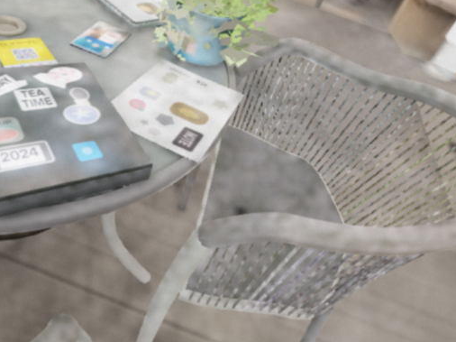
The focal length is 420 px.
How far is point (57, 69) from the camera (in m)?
0.61
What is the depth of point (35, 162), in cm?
46.2
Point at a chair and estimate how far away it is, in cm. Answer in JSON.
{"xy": [288, 216], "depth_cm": 58.2}
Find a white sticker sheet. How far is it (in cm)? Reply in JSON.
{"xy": [170, 99], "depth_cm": 66.9}
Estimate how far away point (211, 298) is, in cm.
75.5
